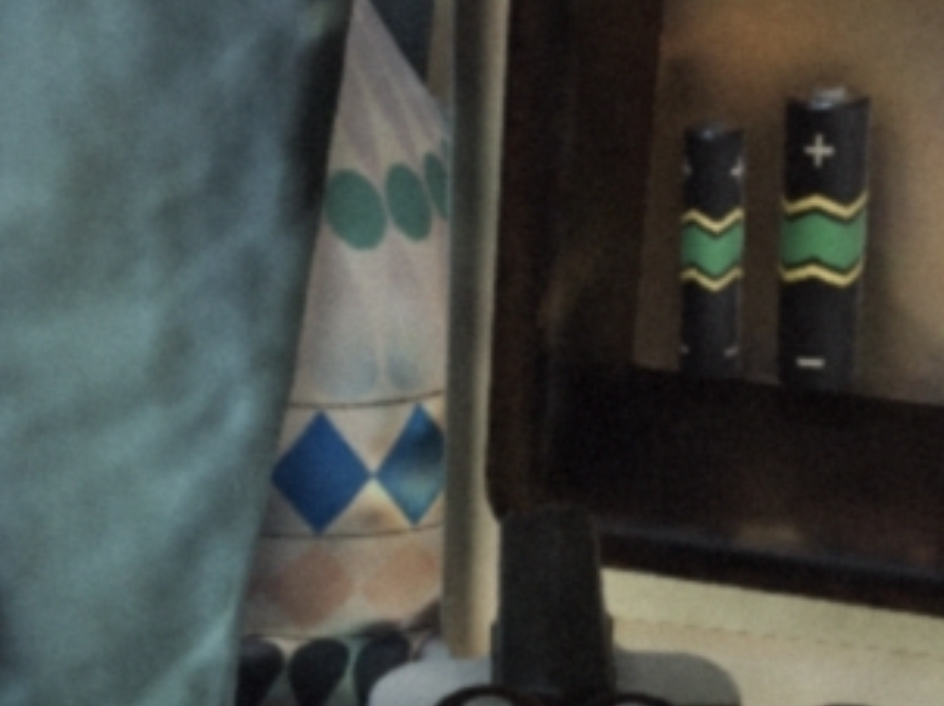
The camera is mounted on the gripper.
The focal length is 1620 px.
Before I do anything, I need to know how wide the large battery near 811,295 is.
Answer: approx. 1.2 cm
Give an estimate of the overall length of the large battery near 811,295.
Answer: approx. 5.0 cm
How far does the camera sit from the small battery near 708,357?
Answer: approx. 26.7 cm
